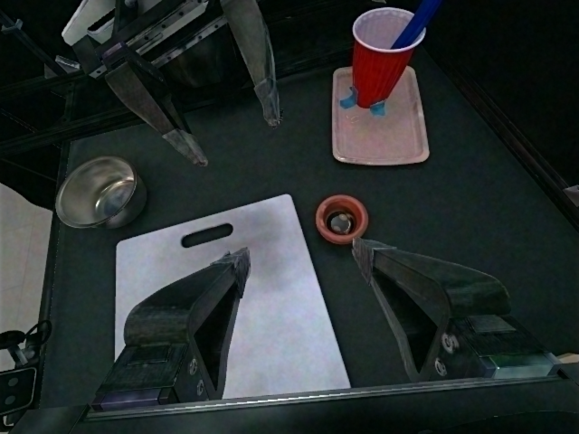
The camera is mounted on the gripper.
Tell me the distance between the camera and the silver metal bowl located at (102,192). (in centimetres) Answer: 39.4 centimeters.
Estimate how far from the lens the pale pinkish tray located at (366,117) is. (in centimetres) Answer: 40.9 centimeters.
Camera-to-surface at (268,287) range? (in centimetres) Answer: 30.9 centimeters.
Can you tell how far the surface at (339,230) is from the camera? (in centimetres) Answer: 32.8 centimeters.
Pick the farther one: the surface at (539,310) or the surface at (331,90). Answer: The surface at (331,90).
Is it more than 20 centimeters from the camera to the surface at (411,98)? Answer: Yes.
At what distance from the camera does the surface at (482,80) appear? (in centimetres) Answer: 40.1 centimeters.
